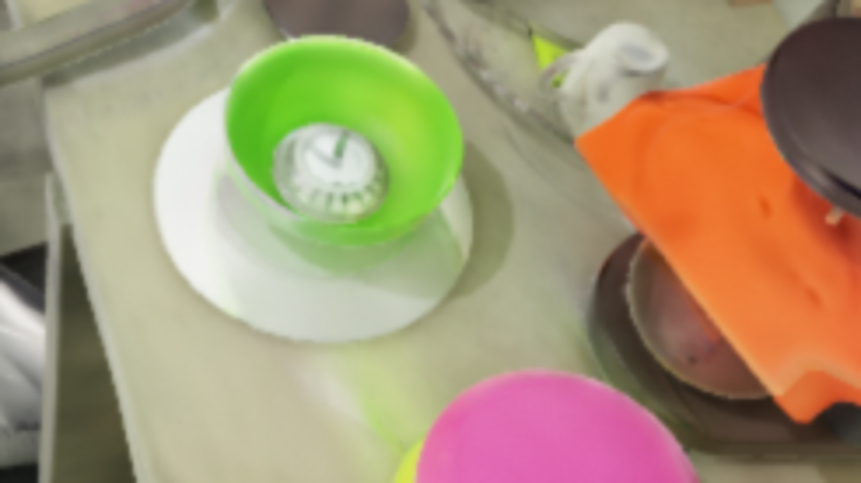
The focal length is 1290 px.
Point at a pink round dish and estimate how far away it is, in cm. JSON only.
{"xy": [505, 474], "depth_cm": 73.6}
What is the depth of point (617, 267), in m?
0.884
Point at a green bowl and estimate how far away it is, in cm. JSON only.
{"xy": [250, 113], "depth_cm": 87.3}
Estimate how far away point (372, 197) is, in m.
0.864
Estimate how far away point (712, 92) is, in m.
0.844
